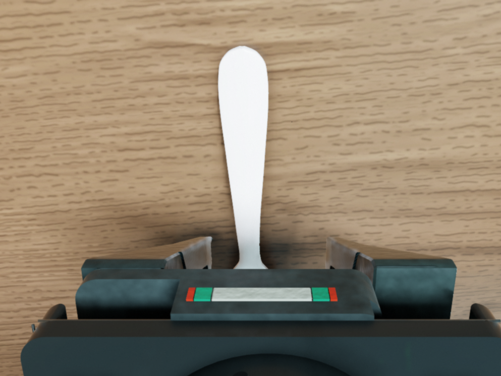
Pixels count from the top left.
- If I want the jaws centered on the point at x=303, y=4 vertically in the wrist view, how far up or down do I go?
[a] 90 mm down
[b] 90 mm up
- [b] 90 mm up
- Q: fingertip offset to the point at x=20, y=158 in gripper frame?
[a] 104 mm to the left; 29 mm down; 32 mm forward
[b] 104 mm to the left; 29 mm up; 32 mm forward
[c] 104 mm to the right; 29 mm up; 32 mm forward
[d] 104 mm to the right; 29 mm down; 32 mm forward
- [b] 104 mm to the left; 29 mm up; 32 mm forward
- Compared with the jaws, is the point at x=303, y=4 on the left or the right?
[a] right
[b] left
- [a] right
